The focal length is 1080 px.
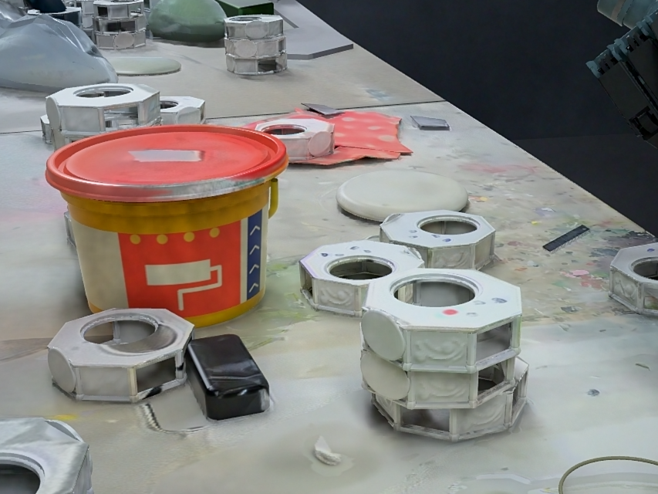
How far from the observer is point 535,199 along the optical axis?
1.38 metres

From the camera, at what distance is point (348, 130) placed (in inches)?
67.89

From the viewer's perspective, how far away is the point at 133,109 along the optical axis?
1.27 metres

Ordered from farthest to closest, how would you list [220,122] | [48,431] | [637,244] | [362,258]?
[220,122], [637,244], [362,258], [48,431]

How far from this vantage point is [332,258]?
3.613ft

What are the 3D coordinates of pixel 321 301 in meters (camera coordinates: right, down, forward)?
(-0.008, 0.053, 1.060)

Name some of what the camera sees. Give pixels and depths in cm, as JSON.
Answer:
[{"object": "red lid", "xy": [172, 154], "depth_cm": 103.1}, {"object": "small black case", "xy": [231, 379], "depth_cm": 87.3}]

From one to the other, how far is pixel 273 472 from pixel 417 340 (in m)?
0.14

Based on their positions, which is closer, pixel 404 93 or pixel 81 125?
pixel 81 125

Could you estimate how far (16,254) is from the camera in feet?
4.07

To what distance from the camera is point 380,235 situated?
3.928 feet

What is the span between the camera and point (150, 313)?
3.213ft

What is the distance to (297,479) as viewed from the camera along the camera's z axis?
0.78 m

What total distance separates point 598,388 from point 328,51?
161.2 cm

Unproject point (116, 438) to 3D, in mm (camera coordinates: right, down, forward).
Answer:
(-165, 148, 841)

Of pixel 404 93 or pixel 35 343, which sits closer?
pixel 35 343

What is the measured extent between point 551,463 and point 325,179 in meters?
0.76

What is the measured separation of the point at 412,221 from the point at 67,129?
0.39 m
